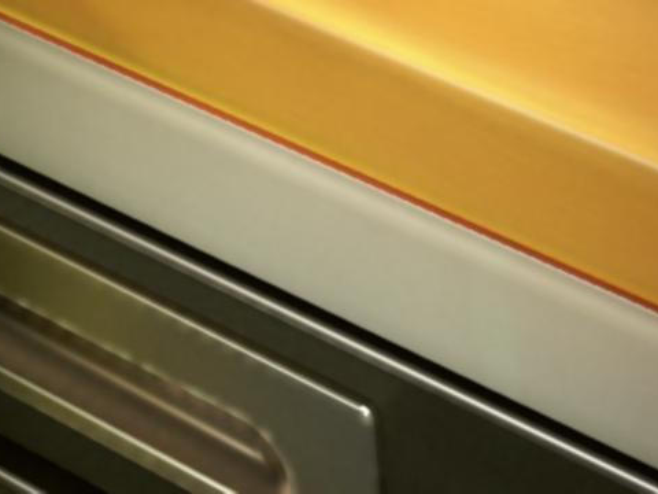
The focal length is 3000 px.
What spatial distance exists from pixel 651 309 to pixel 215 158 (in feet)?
0.348

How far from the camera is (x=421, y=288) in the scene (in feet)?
1.909

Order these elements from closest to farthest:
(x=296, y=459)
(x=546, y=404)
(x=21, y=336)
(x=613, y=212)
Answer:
(x=613, y=212), (x=546, y=404), (x=296, y=459), (x=21, y=336)

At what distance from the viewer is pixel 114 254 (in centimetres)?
64.3

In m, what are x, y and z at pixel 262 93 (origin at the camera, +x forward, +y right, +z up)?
(0.584, -0.013, 0.030)

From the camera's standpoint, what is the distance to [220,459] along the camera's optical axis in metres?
0.666

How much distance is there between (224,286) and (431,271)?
62 mm

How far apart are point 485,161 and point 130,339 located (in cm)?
12.7

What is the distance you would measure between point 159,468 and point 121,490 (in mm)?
25

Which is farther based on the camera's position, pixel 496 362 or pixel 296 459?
pixel 296 459

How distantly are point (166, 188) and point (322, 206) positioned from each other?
1.81 inches

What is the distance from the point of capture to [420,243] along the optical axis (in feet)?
1.884

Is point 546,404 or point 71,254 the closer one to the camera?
point 546,404

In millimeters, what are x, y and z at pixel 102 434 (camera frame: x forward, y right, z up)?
(680, -51, -42)

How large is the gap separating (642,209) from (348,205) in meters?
0.073

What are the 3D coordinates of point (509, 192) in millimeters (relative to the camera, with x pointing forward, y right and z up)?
(551, 33, 10)

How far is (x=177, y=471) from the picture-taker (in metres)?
0.667

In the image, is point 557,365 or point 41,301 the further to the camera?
point 41,301

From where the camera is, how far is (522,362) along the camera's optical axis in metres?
0.574

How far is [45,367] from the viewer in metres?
0.694

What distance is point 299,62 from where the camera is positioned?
57.1 cm

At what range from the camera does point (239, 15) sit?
0.576 meters

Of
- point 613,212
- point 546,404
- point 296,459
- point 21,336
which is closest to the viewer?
point 613,212
